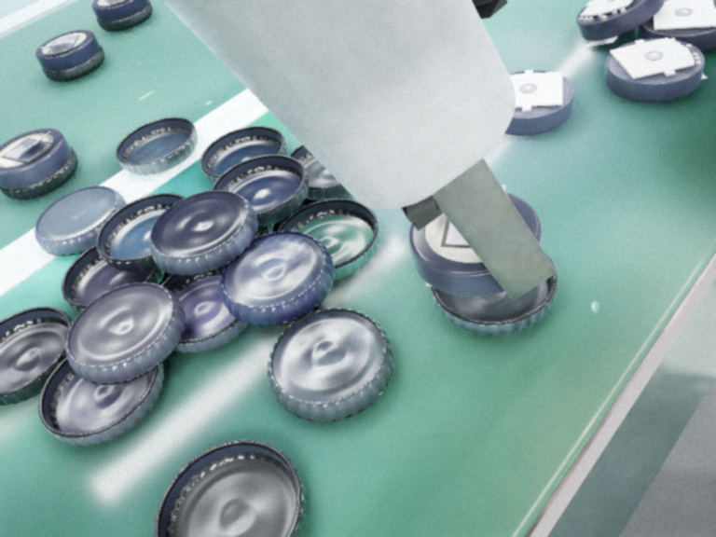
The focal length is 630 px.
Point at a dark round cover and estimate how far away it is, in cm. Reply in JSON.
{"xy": [224, 222], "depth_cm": 31.1}
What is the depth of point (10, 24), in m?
0.683
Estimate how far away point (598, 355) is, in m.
0.255
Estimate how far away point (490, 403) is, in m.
0.249
